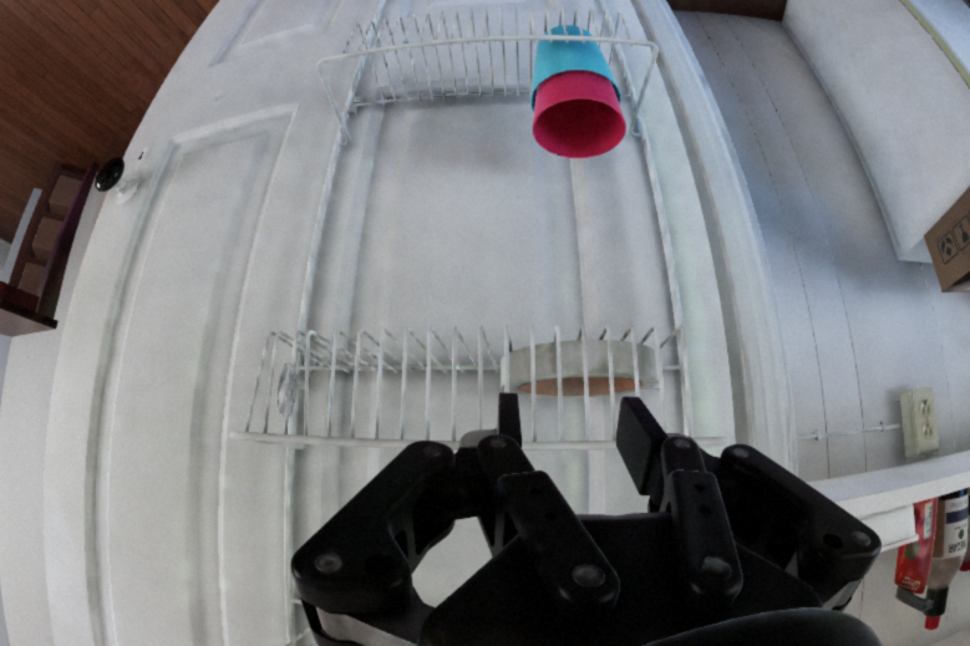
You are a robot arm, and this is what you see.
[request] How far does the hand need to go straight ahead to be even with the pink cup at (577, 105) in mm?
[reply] 262
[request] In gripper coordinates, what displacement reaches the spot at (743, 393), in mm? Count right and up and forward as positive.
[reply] +213, -75, +193
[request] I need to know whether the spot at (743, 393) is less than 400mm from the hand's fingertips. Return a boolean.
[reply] true
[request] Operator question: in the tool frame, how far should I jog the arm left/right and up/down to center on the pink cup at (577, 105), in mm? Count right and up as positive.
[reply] +49, +185
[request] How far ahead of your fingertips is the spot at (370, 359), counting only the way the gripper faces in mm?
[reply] 185
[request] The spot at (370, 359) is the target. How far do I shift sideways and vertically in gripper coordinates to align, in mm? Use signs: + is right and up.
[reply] -131, -39
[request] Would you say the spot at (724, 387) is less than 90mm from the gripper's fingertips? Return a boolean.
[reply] false
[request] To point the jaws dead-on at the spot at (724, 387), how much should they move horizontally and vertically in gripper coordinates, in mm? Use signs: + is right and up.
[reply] +160, -50
